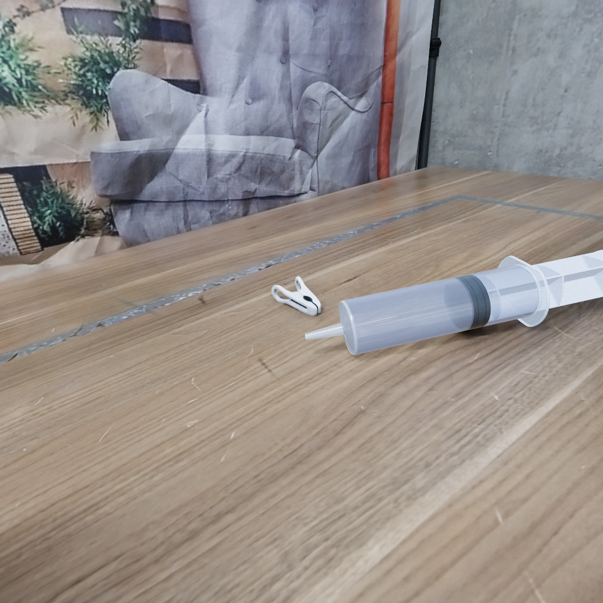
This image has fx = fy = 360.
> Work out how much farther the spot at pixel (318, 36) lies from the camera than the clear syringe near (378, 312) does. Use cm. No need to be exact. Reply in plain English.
It's 39cm farther away.
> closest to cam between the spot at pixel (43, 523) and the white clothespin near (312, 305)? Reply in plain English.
The spot at pixel (43, 523), I think.
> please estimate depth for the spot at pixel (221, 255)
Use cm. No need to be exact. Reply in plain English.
Roughly 56cm from the viewpoint.
